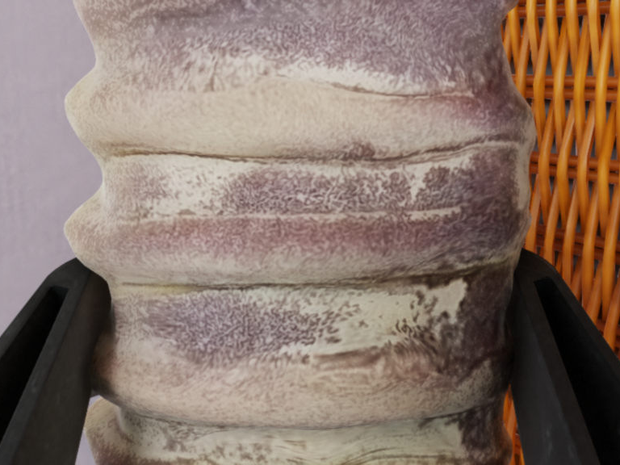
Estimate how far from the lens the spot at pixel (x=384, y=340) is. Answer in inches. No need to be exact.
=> 4
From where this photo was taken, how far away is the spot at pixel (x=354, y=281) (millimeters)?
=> 96
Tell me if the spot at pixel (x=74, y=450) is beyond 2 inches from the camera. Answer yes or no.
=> Yes
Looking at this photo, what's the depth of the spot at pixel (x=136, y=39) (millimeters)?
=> 97
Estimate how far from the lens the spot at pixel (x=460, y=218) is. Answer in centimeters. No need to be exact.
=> 10
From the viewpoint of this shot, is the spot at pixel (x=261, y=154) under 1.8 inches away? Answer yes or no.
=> No
